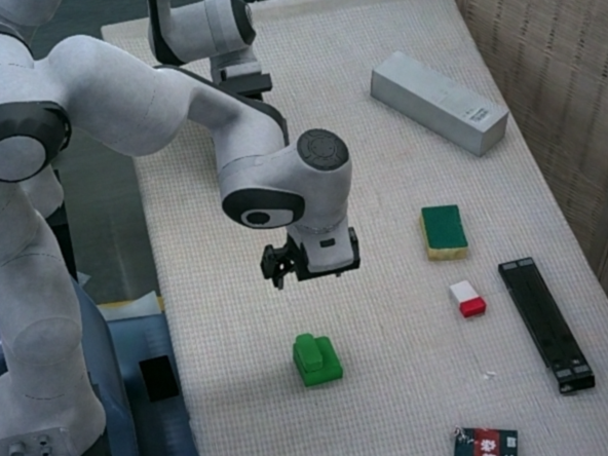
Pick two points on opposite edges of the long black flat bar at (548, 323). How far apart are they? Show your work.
Actual size ≈ 6.3 cm
Endpoints: (530, 334), (563, 316)
Size in the image = √((563 − 530)² + (334 − 316)²) = 38 px
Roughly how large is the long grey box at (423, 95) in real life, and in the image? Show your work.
Actual size ≈ 27.5 cm
Endpoints: (374, 67), (502, 139)
Size in the image = √((502 − 374)² + (139 − 67)²) = 147 px
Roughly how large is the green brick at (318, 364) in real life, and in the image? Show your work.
Actual size ≈ 8.3 cm
Endpoints: (306, 333), (325, 382)
Size in the image = √((325 − 306)² + (382 − 333)²) = 53 px
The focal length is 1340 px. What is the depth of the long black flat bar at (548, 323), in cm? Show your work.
Depth = focal length × actual size / size in the image = 1340 × 6.3 / 38 = 222.2 cm
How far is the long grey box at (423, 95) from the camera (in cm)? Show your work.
Depth = focal length × actual size / size in the image = 1340 × 27.5 / 147 = 250.7 cm
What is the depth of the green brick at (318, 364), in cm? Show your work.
Depth = focal length × actual size / size in the image = 1340 × 8.3 / 53 = 209.8 cm
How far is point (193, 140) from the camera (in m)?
2.490
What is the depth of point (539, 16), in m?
2.693
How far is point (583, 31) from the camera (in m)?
2.634
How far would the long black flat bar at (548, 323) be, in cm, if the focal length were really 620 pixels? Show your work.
Depth = focal length × actual size / size in the image = 620 × 6.3 / 38 = 102.8 cm
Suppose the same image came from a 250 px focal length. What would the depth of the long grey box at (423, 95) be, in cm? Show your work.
Depth = focal length × actual size / size in the image = 250 × 27.5 / 147 = 46.8 cm
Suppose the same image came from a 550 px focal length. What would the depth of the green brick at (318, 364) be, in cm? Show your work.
Depth = focal length × actual size / size in the image = 550 × 8.3 / 53 = 86.1 cm
